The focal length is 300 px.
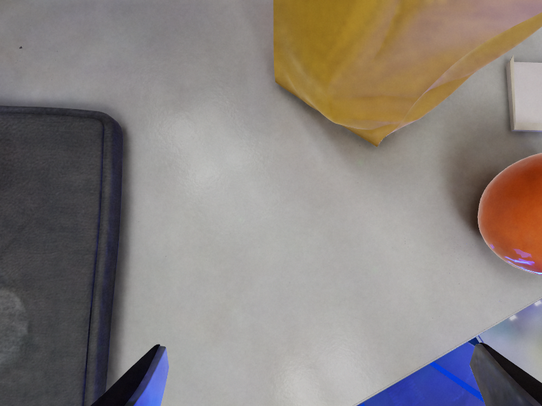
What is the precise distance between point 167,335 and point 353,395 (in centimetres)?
13.8

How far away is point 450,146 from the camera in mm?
220

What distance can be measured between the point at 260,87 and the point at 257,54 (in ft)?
0.09

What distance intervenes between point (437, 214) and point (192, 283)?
18.7 centimetres

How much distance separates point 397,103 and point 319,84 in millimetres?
47

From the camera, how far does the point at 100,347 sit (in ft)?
0.67

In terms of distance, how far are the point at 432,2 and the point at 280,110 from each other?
14.9 centimetres

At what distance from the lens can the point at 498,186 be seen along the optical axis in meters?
0.18

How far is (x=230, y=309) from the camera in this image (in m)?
0.22

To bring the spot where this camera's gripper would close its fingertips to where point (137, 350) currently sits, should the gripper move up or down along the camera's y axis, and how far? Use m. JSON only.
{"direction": "down", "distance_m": 0.061}

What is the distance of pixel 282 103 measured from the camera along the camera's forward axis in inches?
9.09

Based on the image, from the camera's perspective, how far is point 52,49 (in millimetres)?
245

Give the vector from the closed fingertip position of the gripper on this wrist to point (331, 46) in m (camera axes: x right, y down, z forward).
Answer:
(0.010, -0.107, 0.033)

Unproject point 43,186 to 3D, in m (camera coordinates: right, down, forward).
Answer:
(-0.151, -0.011, 0.210)

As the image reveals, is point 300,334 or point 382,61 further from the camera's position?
point 300,334

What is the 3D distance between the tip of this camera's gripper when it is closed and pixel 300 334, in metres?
0.14

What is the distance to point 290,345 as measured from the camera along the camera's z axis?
0.21 metres

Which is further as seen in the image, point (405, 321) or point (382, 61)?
point (405, 321)

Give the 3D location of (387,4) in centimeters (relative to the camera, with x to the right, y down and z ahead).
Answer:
(3.7, -6.3, 9.3)

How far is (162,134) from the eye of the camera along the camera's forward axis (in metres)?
0.23

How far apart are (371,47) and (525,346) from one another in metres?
1.19

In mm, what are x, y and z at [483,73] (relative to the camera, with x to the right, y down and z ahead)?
(164, -100, 224)

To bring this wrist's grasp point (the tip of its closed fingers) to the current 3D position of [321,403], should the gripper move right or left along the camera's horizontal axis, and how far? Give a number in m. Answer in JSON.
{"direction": "right", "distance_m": 0.021}

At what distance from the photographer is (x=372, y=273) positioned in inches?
8.48
